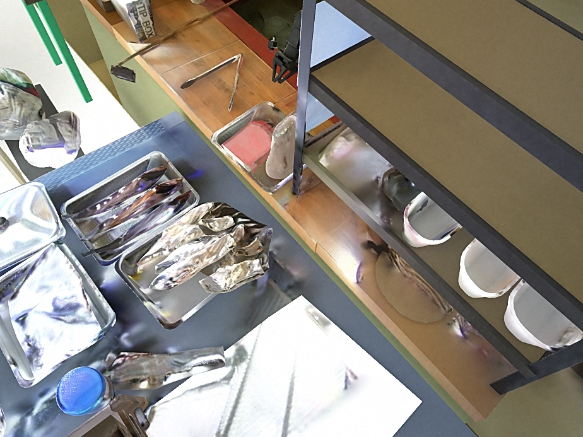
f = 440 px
In the comparison between the rack at (518, 156) and the foil wrapped food at (249, 272), the closer to the camera is the rack.
Between point (494, 16) and point (427, 278), the nearer to the camera turns out to be point (494, 16).
A straight line from point (4, 203) to the fish at (136, 209) would be 1.4 feet long.
In camera coordinates, the fish at (136, 209) has a depth of 5.1 feet.
The range from the camera to the white cutting board at (315, 424) is 4.1 feet.
The z-distance from the camera to point (405, 198) is 3.9 feet.
As far as I can tell, point (197, 193) is 5.2 feet from the camera.
